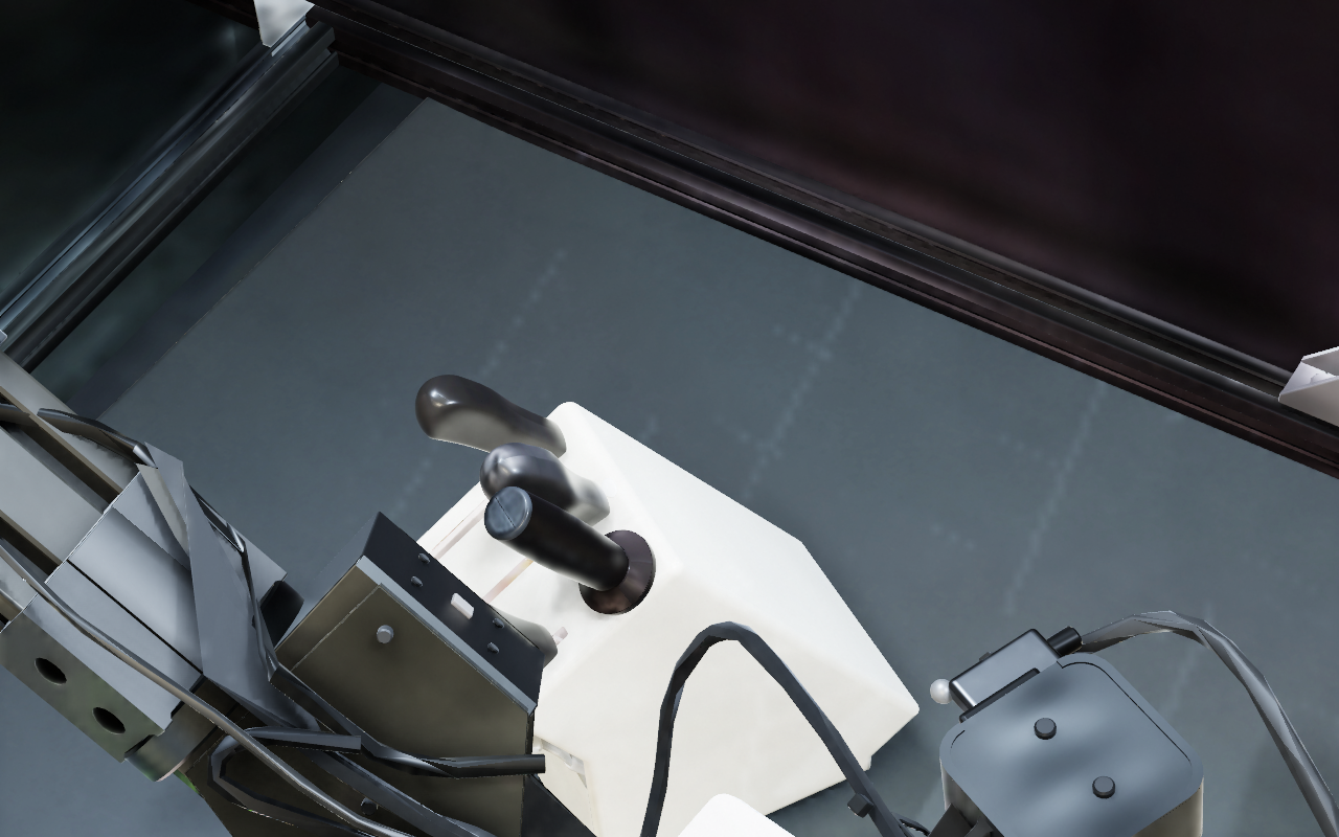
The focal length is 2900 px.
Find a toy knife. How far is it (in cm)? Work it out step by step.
Pixel: (492, 420)
Edge pixels: (484, 450), (498, 393)
Size in pixels = sqrt((498 - 484)^2 + (450 - 393)^2) = 59 px
Physical size ≈ 1.6 cm
Distance from the camera = focal length * physical size / size in pixels = 2900 * 1.6 / 59 = 78.6 cm
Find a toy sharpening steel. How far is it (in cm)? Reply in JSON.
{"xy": [565, 544], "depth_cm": 74.8}
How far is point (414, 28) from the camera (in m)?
1.10
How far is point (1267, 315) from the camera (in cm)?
96.9
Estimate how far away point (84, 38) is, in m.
1.13
